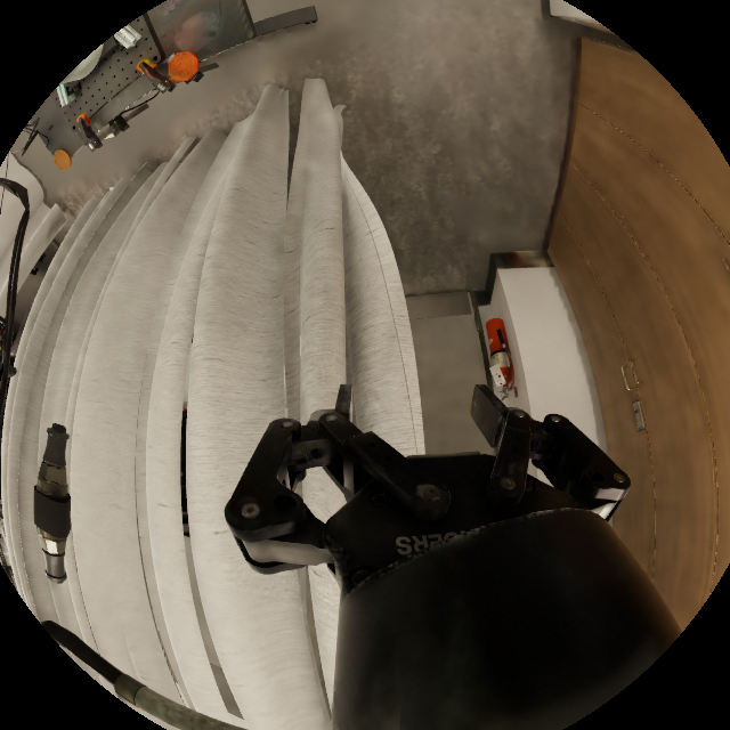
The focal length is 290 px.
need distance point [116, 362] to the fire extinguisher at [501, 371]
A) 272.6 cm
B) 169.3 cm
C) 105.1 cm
B)
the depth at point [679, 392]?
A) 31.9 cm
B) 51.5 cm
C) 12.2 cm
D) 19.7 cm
B)
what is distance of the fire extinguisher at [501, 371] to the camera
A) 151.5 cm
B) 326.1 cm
A)
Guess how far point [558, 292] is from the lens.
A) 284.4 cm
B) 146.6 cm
B)
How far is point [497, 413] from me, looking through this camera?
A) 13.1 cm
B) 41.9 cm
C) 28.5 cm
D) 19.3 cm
A)
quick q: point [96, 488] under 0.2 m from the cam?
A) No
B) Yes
A)
